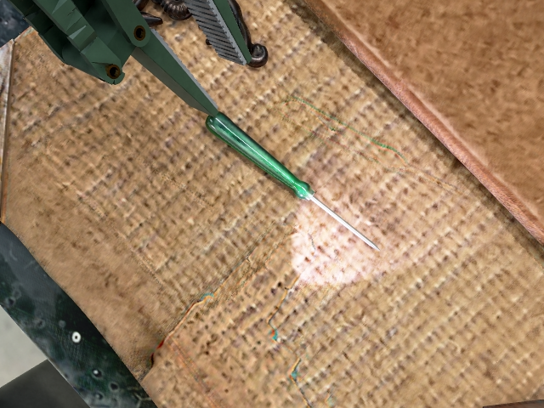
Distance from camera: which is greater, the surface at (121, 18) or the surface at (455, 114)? the surface at (455, 114)
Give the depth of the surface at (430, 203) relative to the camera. around 30.3 centimetres
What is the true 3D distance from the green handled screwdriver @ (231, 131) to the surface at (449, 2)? around 20.4 centimetres
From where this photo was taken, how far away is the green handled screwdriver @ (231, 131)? around 28.8 centimetres
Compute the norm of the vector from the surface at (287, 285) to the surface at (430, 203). around 14.6 centimetres
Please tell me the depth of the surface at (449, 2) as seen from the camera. around 27.5 centimetres
